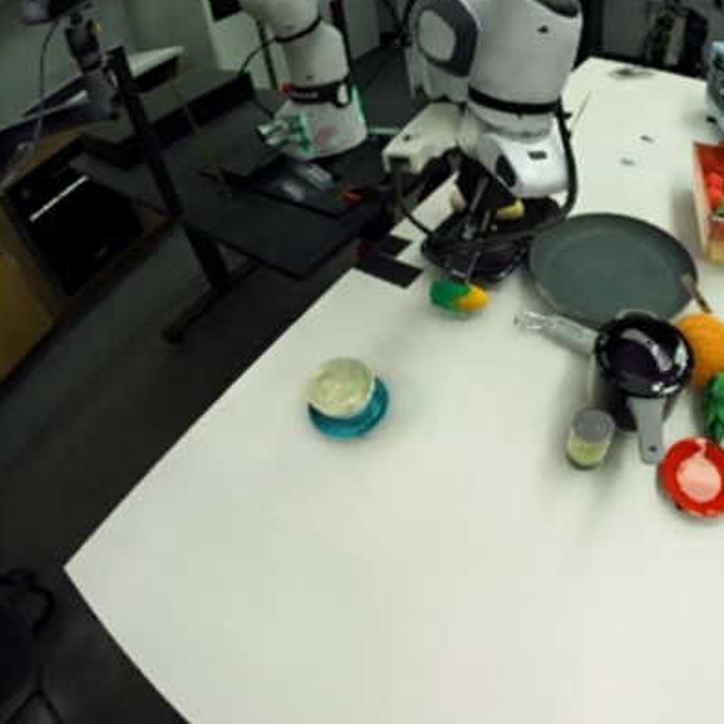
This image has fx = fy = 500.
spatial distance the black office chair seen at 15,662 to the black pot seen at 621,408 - 119 cm
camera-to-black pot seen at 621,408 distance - 46 cm
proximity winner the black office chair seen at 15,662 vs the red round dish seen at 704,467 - The red round dish
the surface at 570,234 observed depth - 71 cm
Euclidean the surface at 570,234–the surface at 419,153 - 39 cm
